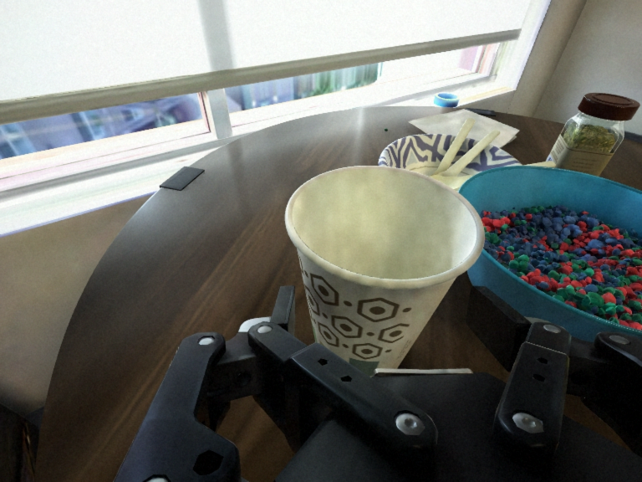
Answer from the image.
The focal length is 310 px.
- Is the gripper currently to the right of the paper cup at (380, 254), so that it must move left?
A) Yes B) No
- B) No
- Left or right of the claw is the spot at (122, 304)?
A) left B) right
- A) left
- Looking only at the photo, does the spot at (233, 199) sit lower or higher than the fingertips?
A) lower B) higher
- B) higher
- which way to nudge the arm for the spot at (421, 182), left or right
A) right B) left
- A) right
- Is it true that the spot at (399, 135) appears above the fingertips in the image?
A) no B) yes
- B) yes
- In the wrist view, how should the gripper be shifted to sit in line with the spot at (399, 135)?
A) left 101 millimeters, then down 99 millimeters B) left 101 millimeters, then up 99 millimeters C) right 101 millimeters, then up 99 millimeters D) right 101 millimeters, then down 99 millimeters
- C) right 101 millimeters, then up 99 millimeters
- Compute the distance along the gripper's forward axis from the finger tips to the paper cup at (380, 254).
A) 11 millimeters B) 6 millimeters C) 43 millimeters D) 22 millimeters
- C) 43 millimeters
